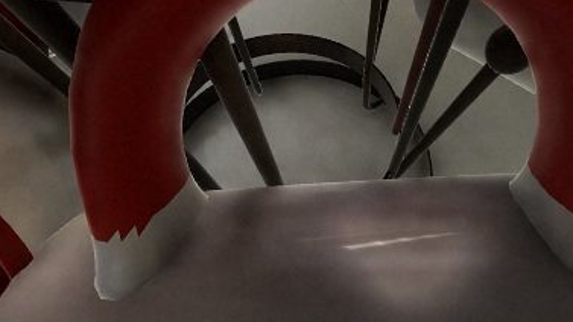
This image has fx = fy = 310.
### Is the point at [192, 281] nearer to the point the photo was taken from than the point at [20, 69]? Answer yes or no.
Yes.

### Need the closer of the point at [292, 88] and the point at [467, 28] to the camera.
The point at [467, 28].

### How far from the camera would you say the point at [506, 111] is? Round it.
9 inches.

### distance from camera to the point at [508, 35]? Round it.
3 inches.

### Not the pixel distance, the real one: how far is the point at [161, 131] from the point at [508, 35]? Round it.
3 inches.

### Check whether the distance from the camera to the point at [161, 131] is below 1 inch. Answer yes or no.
No.

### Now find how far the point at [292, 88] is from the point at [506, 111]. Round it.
7 inches.

